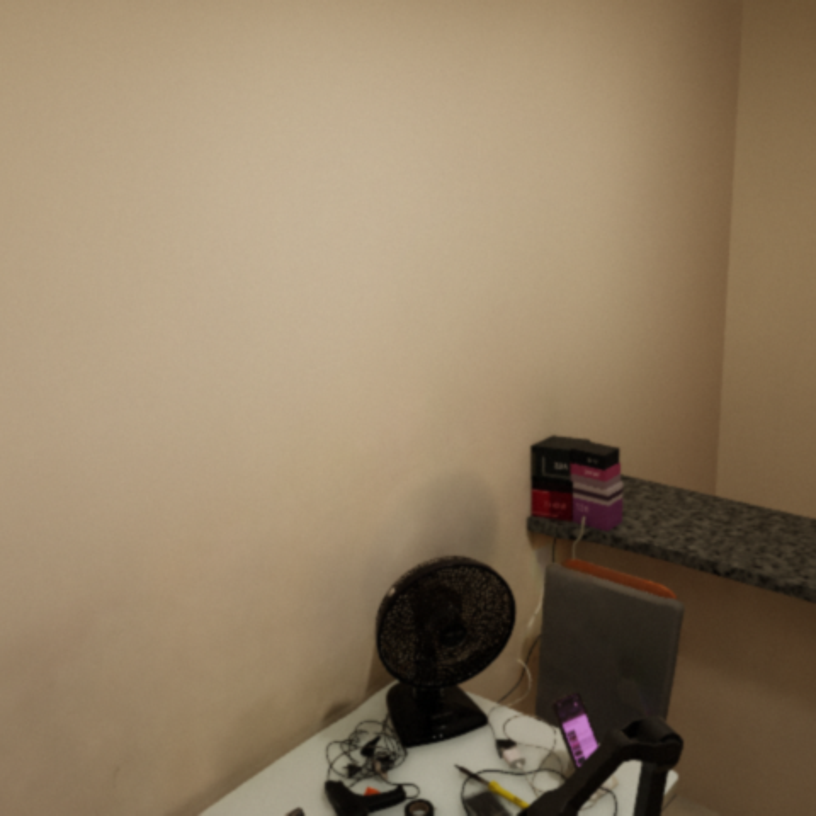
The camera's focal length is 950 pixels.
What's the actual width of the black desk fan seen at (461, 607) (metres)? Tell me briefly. My estimate is 0.33 m.
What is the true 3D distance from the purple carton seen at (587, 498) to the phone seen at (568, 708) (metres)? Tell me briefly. Estimated: 0.87 m.
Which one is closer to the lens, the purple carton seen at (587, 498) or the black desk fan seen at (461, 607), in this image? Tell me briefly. Pretty sure it's the black desk fan.
